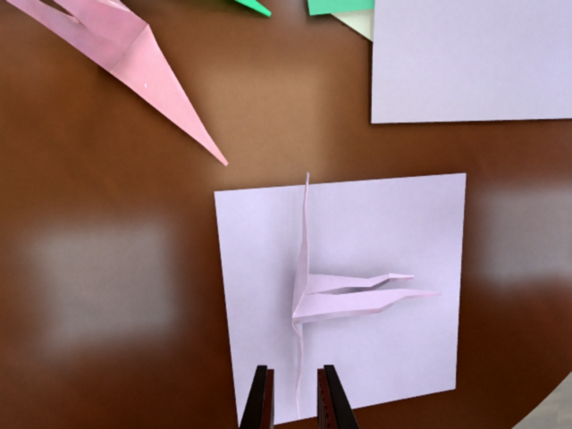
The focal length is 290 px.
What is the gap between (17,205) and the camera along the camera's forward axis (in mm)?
137

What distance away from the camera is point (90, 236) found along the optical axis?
0.145 m

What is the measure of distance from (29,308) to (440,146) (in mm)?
235

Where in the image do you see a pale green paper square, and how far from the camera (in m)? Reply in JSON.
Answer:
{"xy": [360, 21], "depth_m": 0.147}

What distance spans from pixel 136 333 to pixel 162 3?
165 mm

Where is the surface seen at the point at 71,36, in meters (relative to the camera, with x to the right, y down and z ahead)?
(-0.072, -0.060, 0.098)

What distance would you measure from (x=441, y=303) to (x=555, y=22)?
0.173 metres

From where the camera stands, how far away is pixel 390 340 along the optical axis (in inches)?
7.14

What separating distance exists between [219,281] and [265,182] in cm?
6.0

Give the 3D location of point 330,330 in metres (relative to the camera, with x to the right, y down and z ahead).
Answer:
(0.026, 0.069, 0.173)

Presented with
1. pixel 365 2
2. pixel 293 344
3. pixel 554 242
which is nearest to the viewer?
pixel 365 2

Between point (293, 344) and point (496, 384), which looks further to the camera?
point (496, 384)

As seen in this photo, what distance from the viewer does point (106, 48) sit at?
0.116 metres

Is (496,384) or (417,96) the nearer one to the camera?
(417,96)

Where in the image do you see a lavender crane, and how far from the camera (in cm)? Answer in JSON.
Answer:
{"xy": [315, 288], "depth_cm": 15.2}

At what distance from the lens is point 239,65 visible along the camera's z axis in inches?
5.63

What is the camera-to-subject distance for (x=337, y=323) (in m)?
0.173

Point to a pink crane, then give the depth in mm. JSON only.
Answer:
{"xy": [96, 21], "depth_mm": 99}

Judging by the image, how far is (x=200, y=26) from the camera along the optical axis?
5.40 inches

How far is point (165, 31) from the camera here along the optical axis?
135mm
